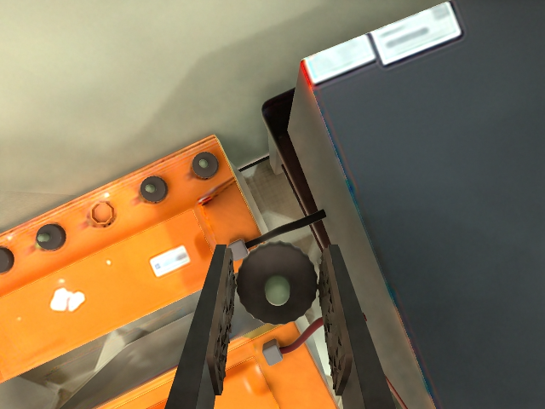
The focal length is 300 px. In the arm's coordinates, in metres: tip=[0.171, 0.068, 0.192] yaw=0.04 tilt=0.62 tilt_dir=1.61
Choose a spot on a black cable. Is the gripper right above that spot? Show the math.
Black cable: at (316, 218)
Where the gripper would land: (274, 230)
Offset right in the image ≈ 0.042 m
Offset up in the image ≈ 0.015 m
Image right, in the arm's axes = (cos(yaw), sin(yaw)) = (cos(0.04), sin(0.04)) = (0.999, 0.040)
Image up, in the arm's axes = (-sin(yaw), cos(yaw)) = (-0.040, 0.999)
Move = offset right × image right + offset up × image up = 0.042 × (0.999, 0.040) + 0.015 × (-0.040, 0.999) = (0.041, 0.017) m
Goal = tip + move = (0.171, 0.068) + (0.041, 0.017) = (0.212, 0.085) m
Length of the move = √(0.041² + 0.017²) = 0.044 m
Lined up (within 0.02 m)? 0.044 ≥ 0.02, so no
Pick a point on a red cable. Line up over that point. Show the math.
Red cable: at (293, 345)
Where the gripper would land: (274, 230)
Offset right in the image ≈ 0.025 m
Offset up in the image ≈ -0.152 m
Image right, in the arm's axes = (cos(yaw), sin(yaw)) = (cos(0.04), sin(0.04)) = (0.999, 0.040)
Image up, in the arm's axes = (-sin(yaw), cos(yaw)) = (-0.040, 0.999)
Move = offset right × image right + offset up × image up = 0.025 × (0.999, 0.040) + (-0.152) × (-0.040, 0.999) = (0.031, -0.151) m
Goal = tip + move = (0.171, 0.068) + (0.031, -0.151) = (0.202, -0.083) m
Length of the move = √(0.031² + (-0.151)²) = 0.154 m
Lined up to begin with (within 0.02 m)? 0.154 ≥ 0.02, so no
